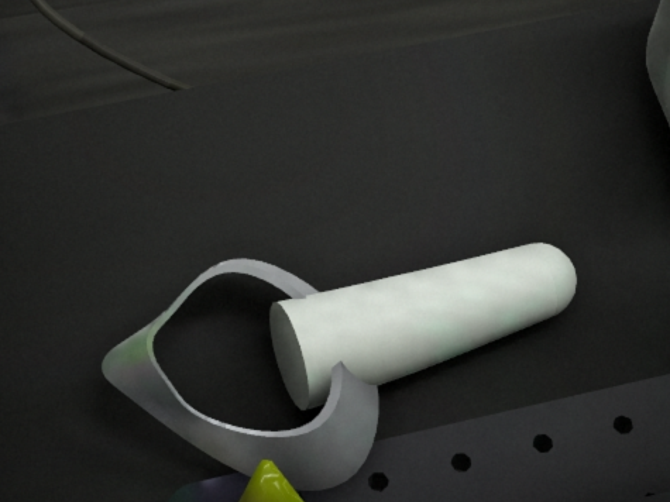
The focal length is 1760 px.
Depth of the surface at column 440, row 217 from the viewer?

It's roughly 57.3 cm from the lens.

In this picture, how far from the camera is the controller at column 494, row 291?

Roughly 53.0 cm.

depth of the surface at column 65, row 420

I'd say 53.2 cm.

